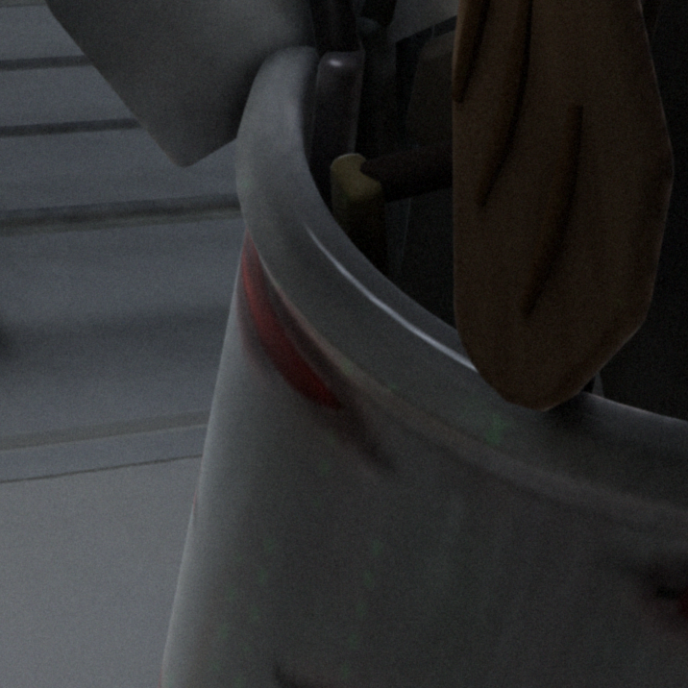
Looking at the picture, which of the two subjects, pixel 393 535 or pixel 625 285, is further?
pixel 393 535

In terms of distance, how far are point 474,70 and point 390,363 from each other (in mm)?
69

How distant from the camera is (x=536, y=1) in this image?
2.030 feet

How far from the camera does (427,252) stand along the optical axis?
80.1cm

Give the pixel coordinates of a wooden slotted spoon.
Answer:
[588, 145]

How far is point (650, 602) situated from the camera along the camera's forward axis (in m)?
0.69

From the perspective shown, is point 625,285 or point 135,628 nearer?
point 625,285

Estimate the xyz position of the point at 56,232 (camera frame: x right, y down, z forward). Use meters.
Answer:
(-0.057, -0.022, 0.949)

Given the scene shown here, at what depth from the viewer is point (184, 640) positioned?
76.6 cm

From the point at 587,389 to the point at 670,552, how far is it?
0.03m

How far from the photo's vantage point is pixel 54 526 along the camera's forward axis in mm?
917

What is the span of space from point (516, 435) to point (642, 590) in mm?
32

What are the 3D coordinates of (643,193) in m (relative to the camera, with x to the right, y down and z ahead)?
(0.038, -0.019, 0.618)

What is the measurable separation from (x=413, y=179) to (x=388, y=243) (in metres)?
0.06

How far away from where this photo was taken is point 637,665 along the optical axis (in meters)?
0.70

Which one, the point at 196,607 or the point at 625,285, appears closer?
the point at 625,285

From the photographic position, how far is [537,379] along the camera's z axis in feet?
2.10

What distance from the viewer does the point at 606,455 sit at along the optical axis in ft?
2.21
